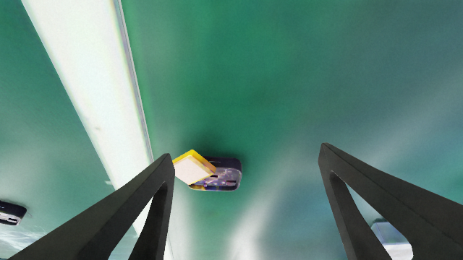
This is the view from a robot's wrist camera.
Q1. do i go right to grab the black circuit board case seen at <188, 170>? True or false?
A1. false

Q2. my fingertips and point <207, 85>: how far apart?
A2. Distance from the claw tips to point <207, 85> is estimated at 5.6 cm.

Q3. Please find the distance between point <320, 180> and the gripper's fingertips.
A3. Point <320, 180> lies roughly 14.7 cm from the fingertips.

Q4. How far ahead of your fingertips is the black circuit board case seen at <188, 170>, counting only the way the gripper faces?
A4. The black circuit board case seen at <188, 170> lies ahead of the gripper tips, along the gripper axis, by 3.4 cm.

Q5. how much left or right till im lined up with point <220, 150>
A5. The lateral offset of point <220, 150> from the gripper fingertips is 1.6 cm left.

Q6. fingertips to point <220, 150>, forward component along the gripper's pointing direction only?
A6. In the gripper's forward direction, the gap from the tips to point <220, 150> measures 5.9 cm.

